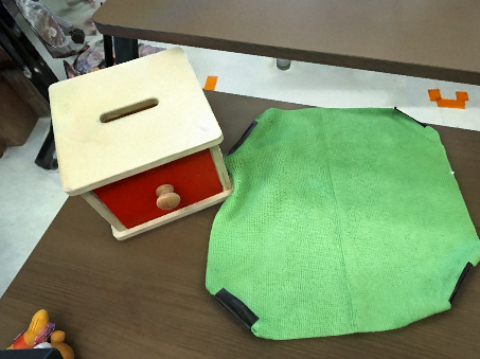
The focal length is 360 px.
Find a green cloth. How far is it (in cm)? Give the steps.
Position in the image: (327, 180)
Endpoints: (212, 225), (471, 219)
Size in pixels = √((471 − 212)² + (225 − 219)²) = 259 px
Actual size ≈ 29.1 cm
Depth = focal length × actual size ÷ size in pixels = 360 × 29.1 ÷ 259 = 40.4 cm
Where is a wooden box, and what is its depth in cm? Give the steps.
Position in the image: (150, 103)
Endpoints: (113, 65), (161, 225)
Size in pixels = √((161 − 113)² + (225 − 65)²) = 167 px
Actual size ≈ 18.3 cm
Depth = focal length × actual size ÷ size in pixels = 360 × 18.3 ÷ 167 = 39.4 cm
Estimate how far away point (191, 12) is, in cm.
41.5
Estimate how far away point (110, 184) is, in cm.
33.5
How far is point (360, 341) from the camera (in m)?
0.337
